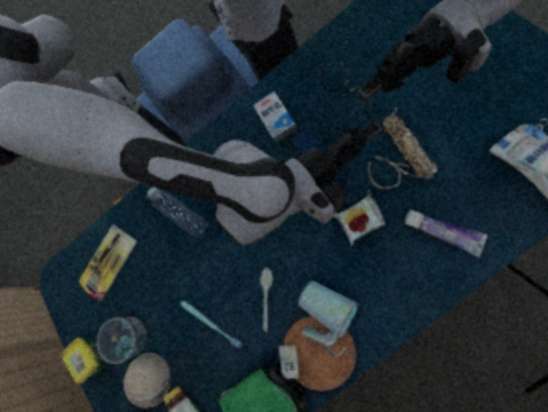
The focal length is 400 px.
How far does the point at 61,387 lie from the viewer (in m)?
1.38

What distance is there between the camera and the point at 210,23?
199.8 centimetres

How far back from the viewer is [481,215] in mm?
862

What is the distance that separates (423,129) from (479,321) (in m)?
0.91

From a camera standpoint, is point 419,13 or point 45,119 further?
point 419,13

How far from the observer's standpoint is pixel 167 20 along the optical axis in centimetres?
206.8

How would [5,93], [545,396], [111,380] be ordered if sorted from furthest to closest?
1. [545,396]
2. [111,380]
3. [5,93]

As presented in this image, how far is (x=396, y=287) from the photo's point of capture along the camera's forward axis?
873 millimetres

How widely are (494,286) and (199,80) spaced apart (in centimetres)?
125.6

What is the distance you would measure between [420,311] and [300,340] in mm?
259

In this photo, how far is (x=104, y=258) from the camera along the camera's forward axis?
3.419ft

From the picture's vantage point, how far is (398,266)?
88.0 centimetres

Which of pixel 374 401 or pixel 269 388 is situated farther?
pixel 374 401

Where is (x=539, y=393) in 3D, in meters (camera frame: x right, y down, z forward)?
(0.874, 0.618, 1.419)

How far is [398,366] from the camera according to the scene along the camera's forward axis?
1525 millimetres

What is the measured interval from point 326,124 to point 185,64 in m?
0.45

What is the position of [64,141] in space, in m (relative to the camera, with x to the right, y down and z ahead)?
(-0.269, -0.083, 0.484)
